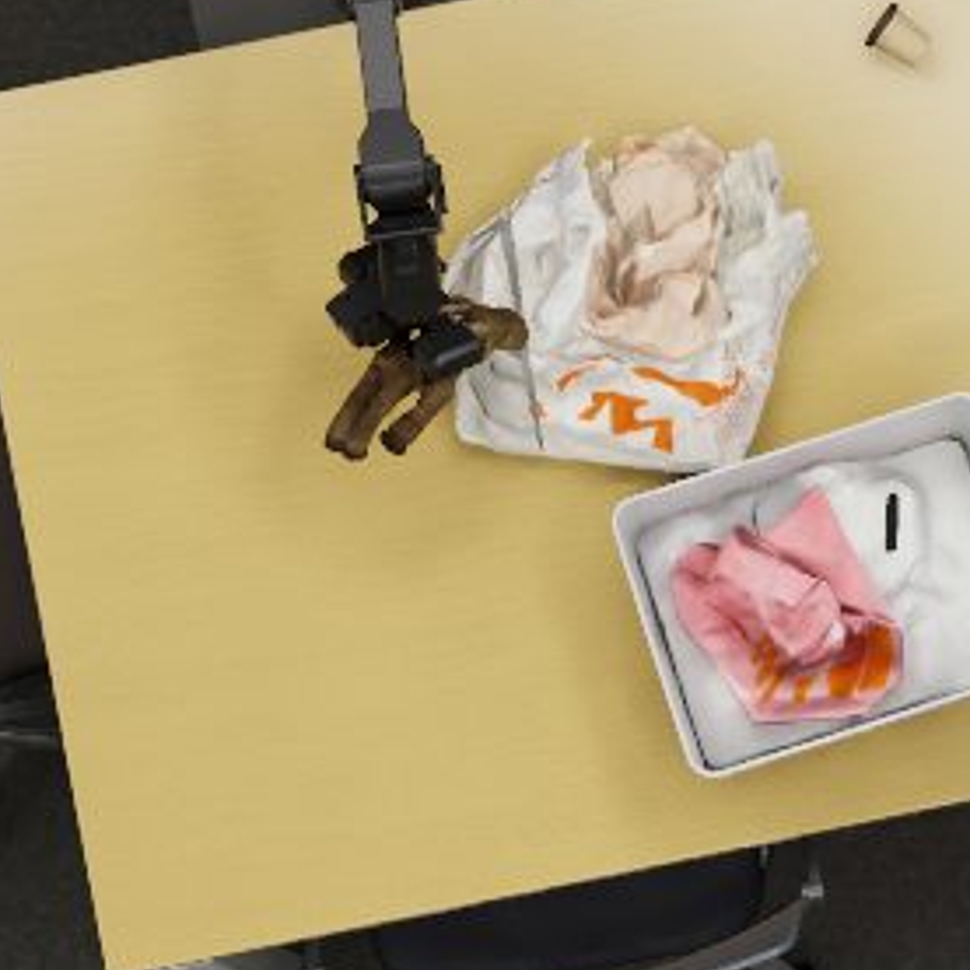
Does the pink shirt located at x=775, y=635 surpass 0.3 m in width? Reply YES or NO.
NO
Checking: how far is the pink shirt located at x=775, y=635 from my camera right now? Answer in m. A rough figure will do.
4.4
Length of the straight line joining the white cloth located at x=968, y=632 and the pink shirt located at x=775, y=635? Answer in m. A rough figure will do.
0.2
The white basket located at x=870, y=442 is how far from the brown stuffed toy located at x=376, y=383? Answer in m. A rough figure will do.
0.5
